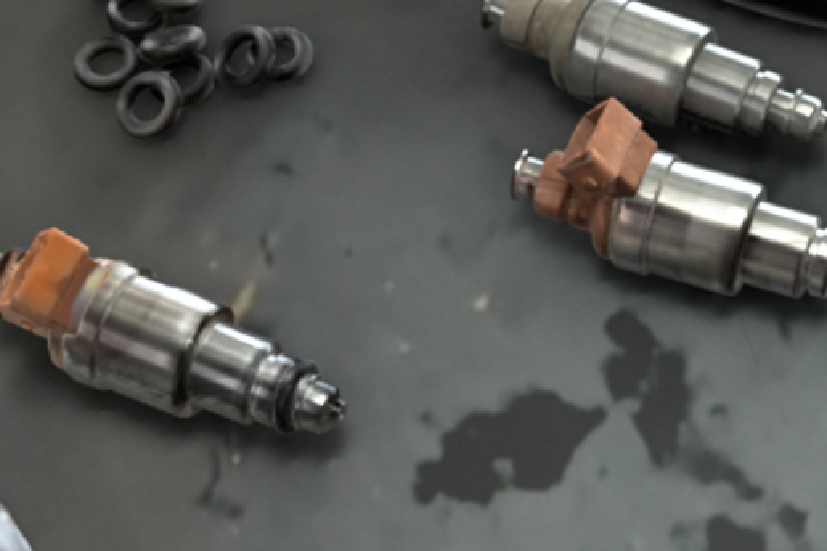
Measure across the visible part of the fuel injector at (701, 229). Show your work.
Actual span ≈ 2.3 cm
Edges: (673, 279), (733, 175)
Span in pixels = sqrt((733 - 673)^2 + (279 - 175)^2) = 120 px
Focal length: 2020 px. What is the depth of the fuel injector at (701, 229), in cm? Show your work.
Depth = focal length * actual span / span in pixels = 2020 * 2.3 / 120 = 38.7 cm
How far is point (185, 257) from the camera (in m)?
0.42
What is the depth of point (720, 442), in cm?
38.3
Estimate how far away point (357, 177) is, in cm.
42.7
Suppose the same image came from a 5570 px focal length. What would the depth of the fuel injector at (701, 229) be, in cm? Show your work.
Depth = focal length * actual span / span in pixels = 5570 * 2.3 / 120 = 106.8 cm
